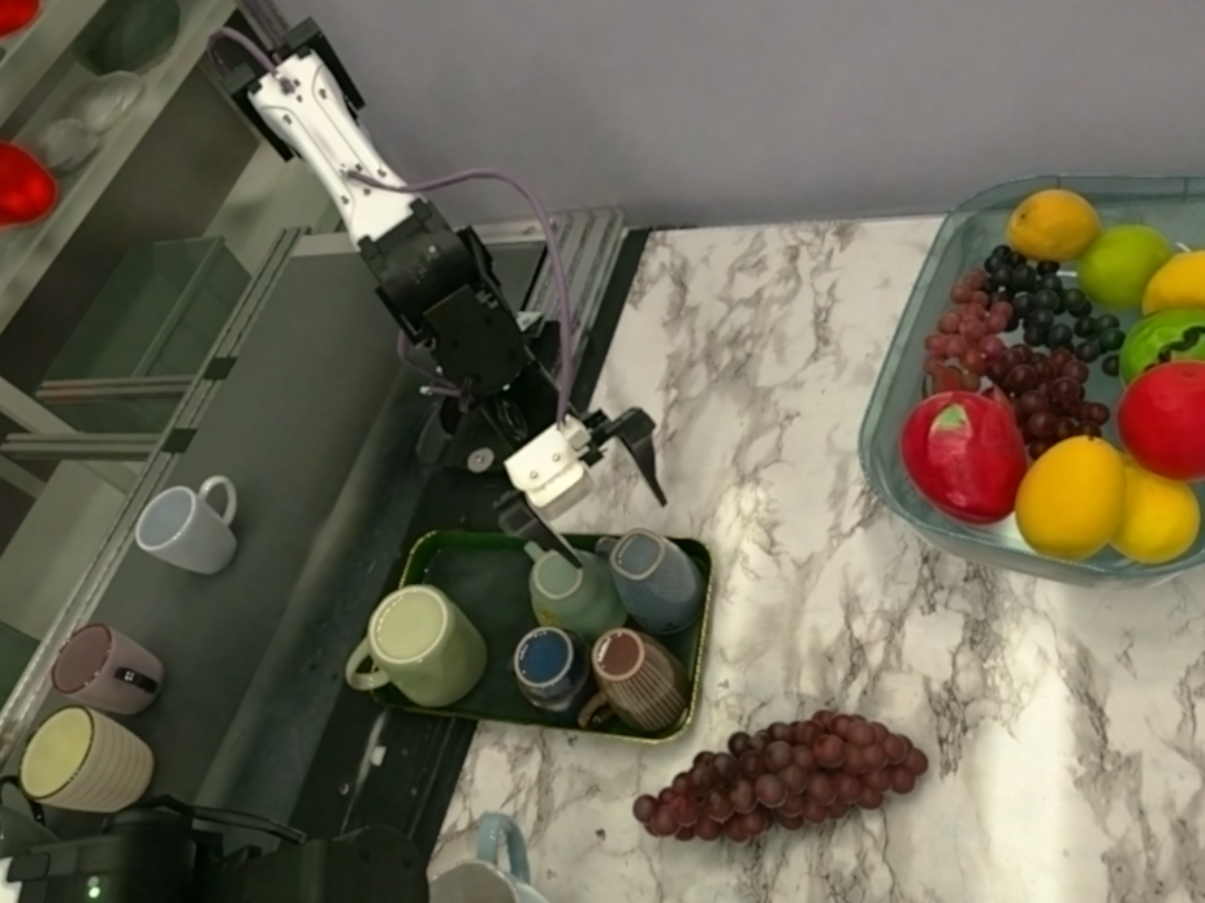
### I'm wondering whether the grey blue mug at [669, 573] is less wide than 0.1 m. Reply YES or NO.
YES

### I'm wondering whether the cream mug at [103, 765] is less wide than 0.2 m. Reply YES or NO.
YES

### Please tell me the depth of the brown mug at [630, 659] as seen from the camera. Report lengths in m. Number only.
0.685

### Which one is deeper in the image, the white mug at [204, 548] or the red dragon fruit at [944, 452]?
white mug

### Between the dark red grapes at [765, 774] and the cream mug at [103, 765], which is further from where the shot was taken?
cream mug

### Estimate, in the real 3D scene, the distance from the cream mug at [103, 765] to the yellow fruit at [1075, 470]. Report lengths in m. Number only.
0.865

